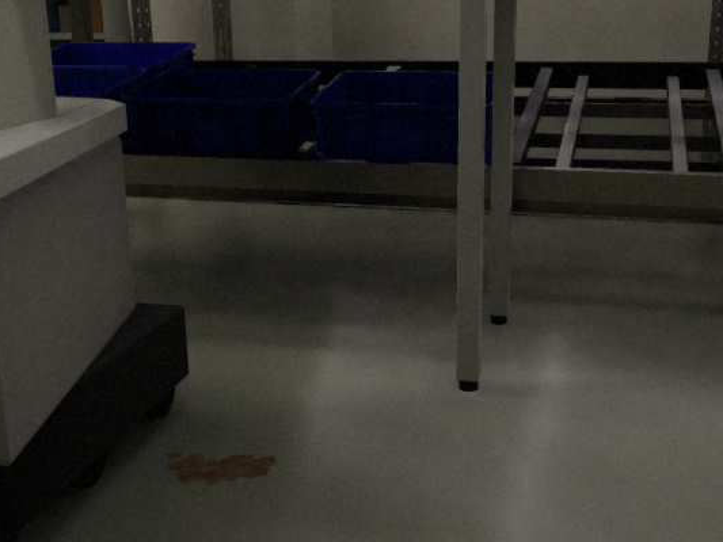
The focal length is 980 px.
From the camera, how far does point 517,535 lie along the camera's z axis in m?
1.321

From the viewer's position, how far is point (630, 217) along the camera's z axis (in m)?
2.097

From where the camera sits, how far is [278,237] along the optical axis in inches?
115.62

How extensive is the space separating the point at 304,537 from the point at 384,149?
110.3 cm

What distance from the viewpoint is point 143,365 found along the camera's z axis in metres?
1.559

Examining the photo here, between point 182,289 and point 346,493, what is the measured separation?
1.127 m

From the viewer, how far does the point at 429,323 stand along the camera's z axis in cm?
216.6

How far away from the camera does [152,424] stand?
66.34 inches

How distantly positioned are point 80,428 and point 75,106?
1.675 ft

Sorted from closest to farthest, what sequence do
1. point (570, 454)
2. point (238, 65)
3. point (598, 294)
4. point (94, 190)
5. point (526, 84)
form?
point (94, 190), point (570, 454), point (598, 294), point (526, 84), point (238, 65)

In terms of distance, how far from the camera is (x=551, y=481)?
1.463m

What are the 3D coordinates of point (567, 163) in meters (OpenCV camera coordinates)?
(0.465, -0.243, 2.213)

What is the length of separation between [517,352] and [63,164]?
103.5 cm

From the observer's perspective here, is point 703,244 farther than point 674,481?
Yes

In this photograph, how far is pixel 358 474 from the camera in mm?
1496

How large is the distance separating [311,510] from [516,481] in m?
0.310

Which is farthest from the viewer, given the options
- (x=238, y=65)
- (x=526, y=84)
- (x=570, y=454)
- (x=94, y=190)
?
(x=238, y=65)

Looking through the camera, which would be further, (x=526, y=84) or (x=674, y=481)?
(x=526, y=84)

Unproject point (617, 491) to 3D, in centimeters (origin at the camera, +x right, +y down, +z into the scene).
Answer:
(37.4, 32.2, 143.2)

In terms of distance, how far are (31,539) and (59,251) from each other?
396 millimetres

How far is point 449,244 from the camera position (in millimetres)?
2824

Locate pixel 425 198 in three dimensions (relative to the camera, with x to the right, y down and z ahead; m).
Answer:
(0.144, -0.164, 2.220)

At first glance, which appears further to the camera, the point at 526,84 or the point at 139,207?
the point at 139,207
